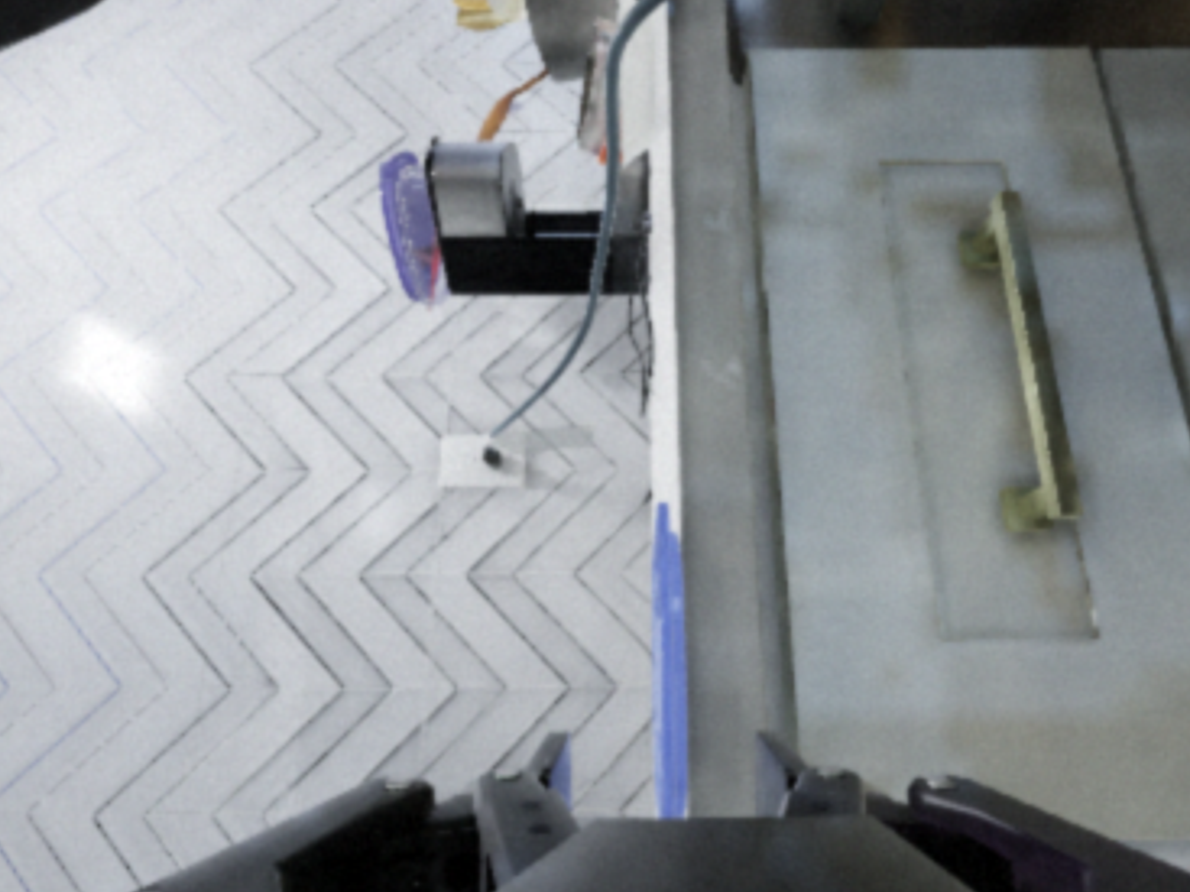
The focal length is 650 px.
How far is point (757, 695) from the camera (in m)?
0.241
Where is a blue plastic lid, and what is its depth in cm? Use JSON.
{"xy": [666, 585], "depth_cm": 22.6}
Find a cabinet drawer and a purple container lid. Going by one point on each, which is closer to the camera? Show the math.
Cabinet drawer: pixel (997, 410), depth ≈ 29.6 cm
Purple container lid: pixel (410, 215), depth ≈ 76.7 cm
Compare the depths: 29.6 < 76.7
Closer to the camera: cabinet drawer
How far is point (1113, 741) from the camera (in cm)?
25.5
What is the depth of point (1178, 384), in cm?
30.2
